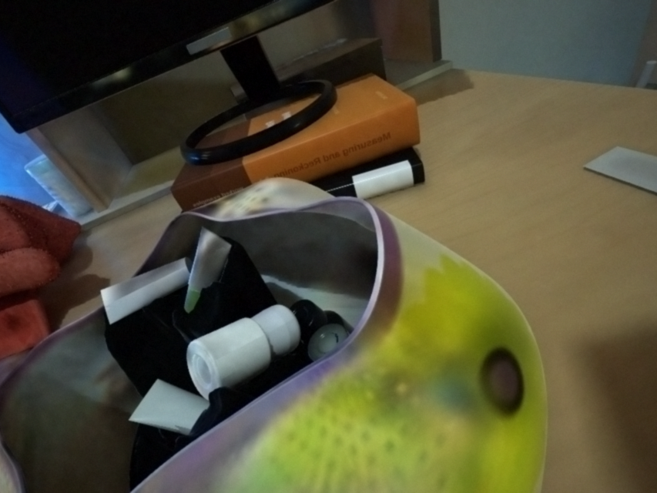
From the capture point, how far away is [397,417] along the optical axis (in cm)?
6.9

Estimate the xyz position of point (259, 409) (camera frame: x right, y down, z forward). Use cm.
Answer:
(-1.8, 4.2, 7.9)

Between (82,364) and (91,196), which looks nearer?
(82,364)

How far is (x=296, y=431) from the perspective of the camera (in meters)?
0.074

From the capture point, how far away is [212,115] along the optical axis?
0.655 metres

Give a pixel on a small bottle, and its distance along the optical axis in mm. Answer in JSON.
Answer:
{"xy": [235, 348], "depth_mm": 102}

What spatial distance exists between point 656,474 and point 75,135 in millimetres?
698

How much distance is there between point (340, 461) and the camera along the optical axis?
0.068 meters

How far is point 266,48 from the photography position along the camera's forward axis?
62.5 cm

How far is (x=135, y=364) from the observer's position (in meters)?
0.147

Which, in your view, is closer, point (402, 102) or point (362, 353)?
point (362, 353)

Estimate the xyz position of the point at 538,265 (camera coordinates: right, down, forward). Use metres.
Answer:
(0.126, 0.011, 0.195)

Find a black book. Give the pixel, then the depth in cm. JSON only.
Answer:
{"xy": [390, 177], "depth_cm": 28.8}

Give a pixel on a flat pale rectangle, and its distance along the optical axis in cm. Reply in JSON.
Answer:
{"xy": [616, 163], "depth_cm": 23.9}

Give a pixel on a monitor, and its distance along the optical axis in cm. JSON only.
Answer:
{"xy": [72, 45], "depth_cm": 31.4}

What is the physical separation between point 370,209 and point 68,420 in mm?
173

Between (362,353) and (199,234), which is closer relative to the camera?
(362,353)

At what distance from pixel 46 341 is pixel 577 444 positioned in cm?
22.9

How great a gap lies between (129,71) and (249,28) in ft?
0.464

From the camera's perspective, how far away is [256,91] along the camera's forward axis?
17.19 inches

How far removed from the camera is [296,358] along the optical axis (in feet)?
0.399
